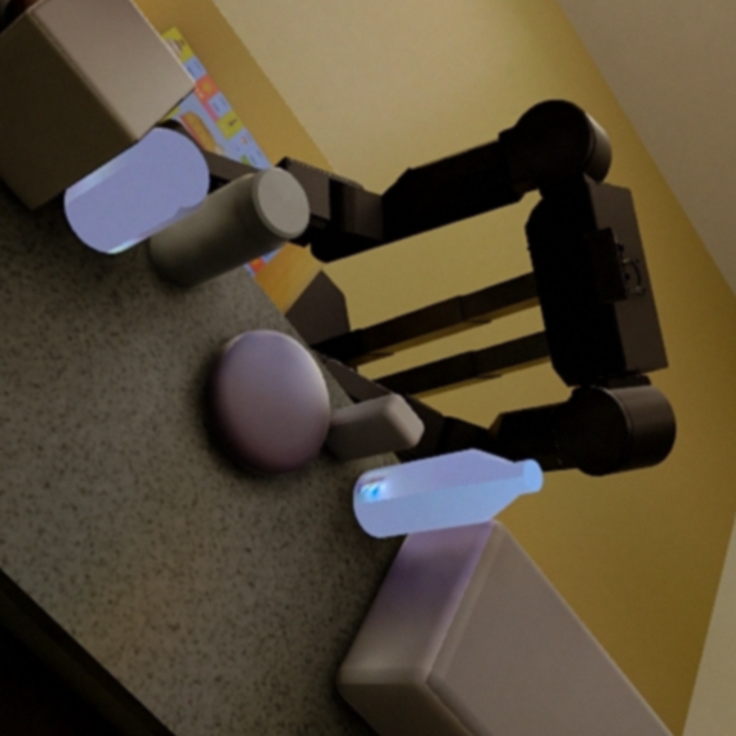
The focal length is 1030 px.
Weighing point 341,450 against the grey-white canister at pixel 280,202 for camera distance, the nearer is the grey-white canister at pixel 280,202.
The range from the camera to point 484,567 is 1.20 m.
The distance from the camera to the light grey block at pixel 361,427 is 1.22 m.
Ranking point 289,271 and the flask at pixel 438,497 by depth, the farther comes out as point 289,271.
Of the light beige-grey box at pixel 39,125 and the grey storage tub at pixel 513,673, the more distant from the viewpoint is the grey storage tub.
